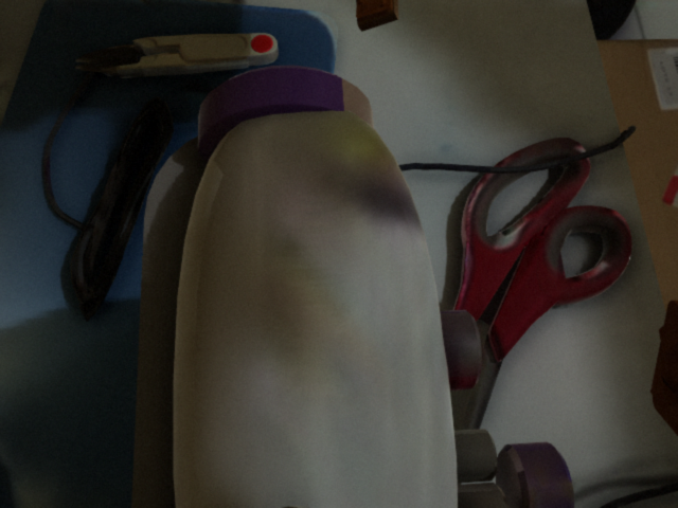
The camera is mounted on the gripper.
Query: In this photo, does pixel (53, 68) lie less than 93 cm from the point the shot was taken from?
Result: Yep
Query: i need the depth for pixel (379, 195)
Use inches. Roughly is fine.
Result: The camera is 6 in from pixel (379, 195).
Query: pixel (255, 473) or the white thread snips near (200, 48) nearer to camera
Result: The nearer one is pixel (255, 473).
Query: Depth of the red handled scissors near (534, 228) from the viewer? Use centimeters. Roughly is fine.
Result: About 34 cm from the camera.
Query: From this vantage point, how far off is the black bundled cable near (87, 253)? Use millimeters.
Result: Somewhere near 333 mm.
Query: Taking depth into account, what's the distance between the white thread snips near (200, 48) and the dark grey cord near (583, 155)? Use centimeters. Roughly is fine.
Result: Roughly 22 cm in a straight line.
